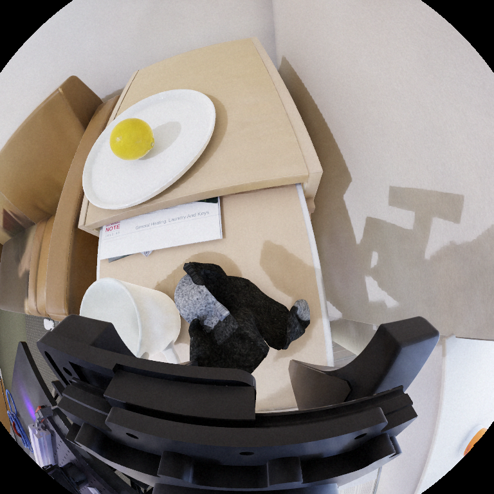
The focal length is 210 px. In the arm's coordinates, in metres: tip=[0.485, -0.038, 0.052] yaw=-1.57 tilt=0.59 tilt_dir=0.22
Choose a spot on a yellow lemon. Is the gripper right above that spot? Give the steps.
Yellow lemon: pixel (127, 134)
Going straight down, the gripper lands at: (256, 343)
Error right in the image ≈ -0.163 m
Error up in the image ≈ 0.255 m
Image right, in the arm's axes = (cos(yaw), sin(yaw)) = (cos(-1.57), sin(-1.57)) = (0.001, -1.000)
Image up, in the arm's axes = (-sin(yaw), cos(yaw)) = (1.000, 0.001)
Move = error right · image right + error up · image up = -0.163 · (0.001, -1.000) + 0.255 · (1.000, 0.001) = (0.255, 0.163) m
New position = tip + move = (0.485, -0.038) + (0.255, 0.163) = (0.740, 0.125) m
Distance to move = √(0.255² + 0.163²) = 0.303 m
Lined up (within 0.02 m)? 0.303 ≥ 0.02, so no
